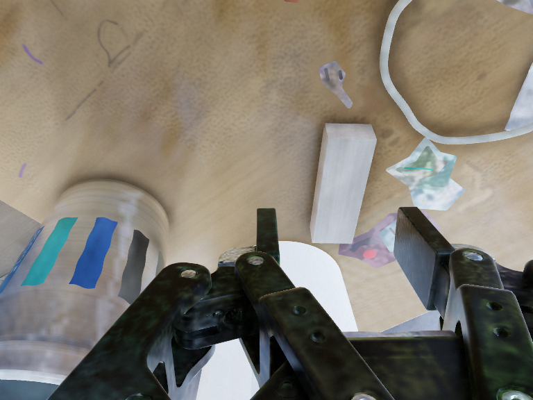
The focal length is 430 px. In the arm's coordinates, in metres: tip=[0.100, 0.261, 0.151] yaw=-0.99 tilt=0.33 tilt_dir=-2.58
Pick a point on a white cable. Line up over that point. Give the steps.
White cable: at (386, 35)
Where the gripper would land: (315, 128)
Gap right in the image ≈ 0.026 m
Gap up in the image ≈ 0.051 m
Image right, in the arm's axes = (cos(yaw), sin(yaw)) = (cos(-0.99), sin(-0.99)) = (0.549, -0.836)
Image up, in the arm's axes = (-sin(yaw), cos(yaw)) = (0.836, 0.549)
Move = gap right × image right + gap up × image up = 0.026 × (0.549, -0.836) + 0.051 × (0.836, 0.549) = (0.057, 0.006) m
New position = tip + move = (0.100, 0.261) + (0.057, 0.006) = (0.157, 0.267) m
Distance to move = √(0.057² + 0.006²) = 0.057 m
Lined up already (within 0.02 m)? 0.057 ≥ 0.02, so no
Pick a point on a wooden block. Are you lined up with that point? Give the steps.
Wooden block: at (338, 215)
Where the gripper would land: (315, 128)
Gap right in the image ≈ 0.015 m
Gap up in the image ≈ -0.048 m
Image right, in the arm's axes = (cos(yaw), sin(yaw)) = (cos(-0.99), sin(-0.99)) = (0.549, -0.836)
Image up, in the arm's axes = (-sin(yaw), cos(yaw)) = (0.836, 0.549)
Move = gap right × image right + gap up × image up = 0.015 × (0.549, -0.836) + (-0.048) × (0.836, 0.549) = (-0.032, -0.039) m
New position = tip + move = (0.100, 0.261) + (-0.032, -0.039) = (0.068, 0.222) m
Distance to move = √((-0.032)² + (-0.039)²) = 0.050 m
Lined up (within 0.02 m)? 0.050 ≥ 0.02, so no
